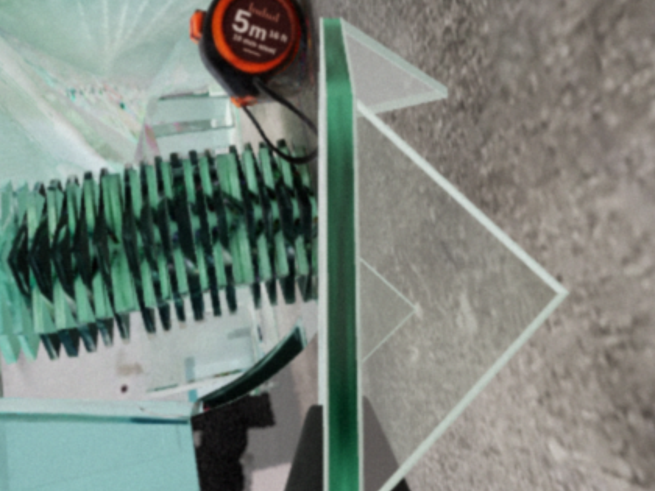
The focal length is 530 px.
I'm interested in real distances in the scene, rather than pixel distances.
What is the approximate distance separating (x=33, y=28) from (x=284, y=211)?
248 mm

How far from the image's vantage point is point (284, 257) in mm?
356

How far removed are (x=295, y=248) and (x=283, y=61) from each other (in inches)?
4.99

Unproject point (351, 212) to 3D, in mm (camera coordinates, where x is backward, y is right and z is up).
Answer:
(-84, 4, 5)

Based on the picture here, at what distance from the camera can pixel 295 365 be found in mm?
372

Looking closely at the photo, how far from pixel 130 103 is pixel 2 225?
23.2 centimetres

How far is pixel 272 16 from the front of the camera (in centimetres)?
29.6

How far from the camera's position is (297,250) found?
0.36m

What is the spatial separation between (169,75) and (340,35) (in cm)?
48.7

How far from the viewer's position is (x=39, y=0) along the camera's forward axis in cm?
36.5

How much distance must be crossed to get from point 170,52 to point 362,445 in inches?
20.29

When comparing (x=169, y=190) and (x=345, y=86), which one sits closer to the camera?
(x=345, y=86)

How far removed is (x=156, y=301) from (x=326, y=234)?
0.993ft

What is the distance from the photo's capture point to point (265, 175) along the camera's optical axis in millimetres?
361

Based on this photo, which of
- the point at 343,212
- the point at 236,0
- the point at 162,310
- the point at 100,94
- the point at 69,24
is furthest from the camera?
the point at 100,94

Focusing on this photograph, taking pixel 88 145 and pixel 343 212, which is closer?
pixel 343 212

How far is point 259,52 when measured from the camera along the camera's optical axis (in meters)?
0.30

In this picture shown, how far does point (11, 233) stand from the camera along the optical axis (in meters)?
0.33

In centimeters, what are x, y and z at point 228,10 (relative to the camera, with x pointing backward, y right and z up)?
(-29.0, -5.7, 13.5)

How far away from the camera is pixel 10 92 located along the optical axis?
406 millimetres

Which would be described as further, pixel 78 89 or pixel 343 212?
pixel 78 89

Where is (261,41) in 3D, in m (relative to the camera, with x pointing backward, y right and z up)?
(-0.296, -0.039, 0.119)

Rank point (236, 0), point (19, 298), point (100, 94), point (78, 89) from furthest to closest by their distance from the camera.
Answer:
point (100, 94), point (78, 89), point (19, 298), point (236, 0)
